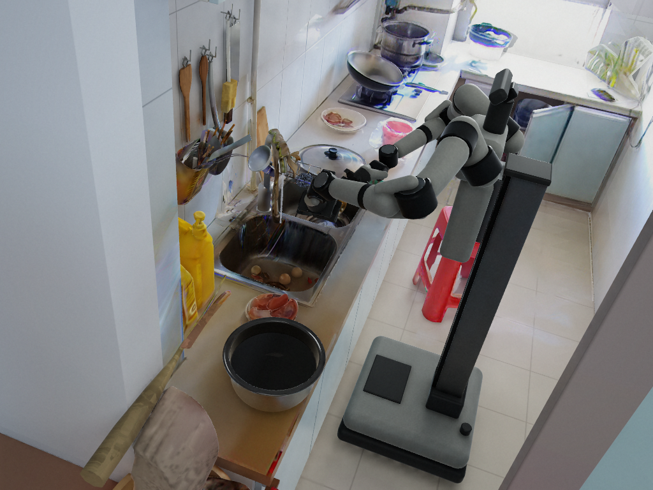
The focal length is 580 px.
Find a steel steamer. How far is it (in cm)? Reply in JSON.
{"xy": [396, 41], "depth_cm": 315.4}
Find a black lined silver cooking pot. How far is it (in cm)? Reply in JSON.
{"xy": [270, 356], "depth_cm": 149.0}
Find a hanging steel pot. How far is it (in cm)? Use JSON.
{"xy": [213, 104], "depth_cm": 172.7}
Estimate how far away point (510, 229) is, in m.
1.696
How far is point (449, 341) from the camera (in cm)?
202.6
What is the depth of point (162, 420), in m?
1.131
